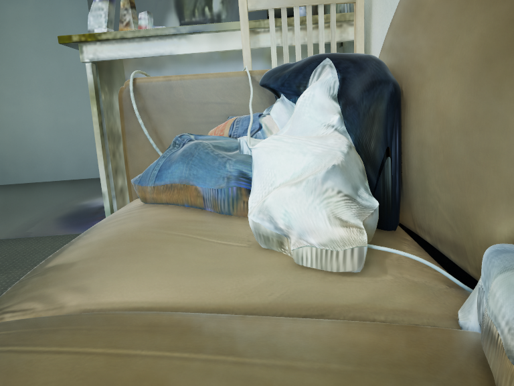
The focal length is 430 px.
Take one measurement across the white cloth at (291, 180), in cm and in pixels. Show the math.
True size ≈ 15.9 cm
Edges: (250, 194), (361, 159)
Size in pixels = √((361 - 250)² + (194 - 159)²) = 116 px
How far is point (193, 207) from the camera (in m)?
0.654
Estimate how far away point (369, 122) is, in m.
0.623
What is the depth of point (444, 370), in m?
0.286
